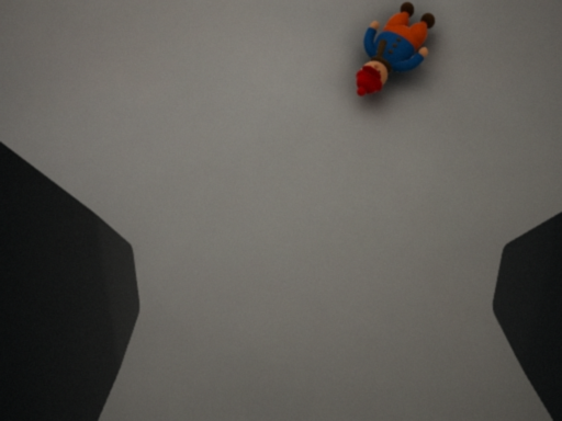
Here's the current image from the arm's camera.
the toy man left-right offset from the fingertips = 0.033 m right
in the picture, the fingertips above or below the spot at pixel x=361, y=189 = below
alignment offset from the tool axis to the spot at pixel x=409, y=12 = 0.042 m right; 0.013 m up
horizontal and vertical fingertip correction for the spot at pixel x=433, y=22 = 0.050 m right; 0.010 m up
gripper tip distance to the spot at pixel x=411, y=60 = 0.146 m
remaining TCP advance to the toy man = 0.142 m
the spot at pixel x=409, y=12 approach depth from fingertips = 0.157 m
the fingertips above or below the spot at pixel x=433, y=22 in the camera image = below
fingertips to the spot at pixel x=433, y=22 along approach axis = 0.154 m
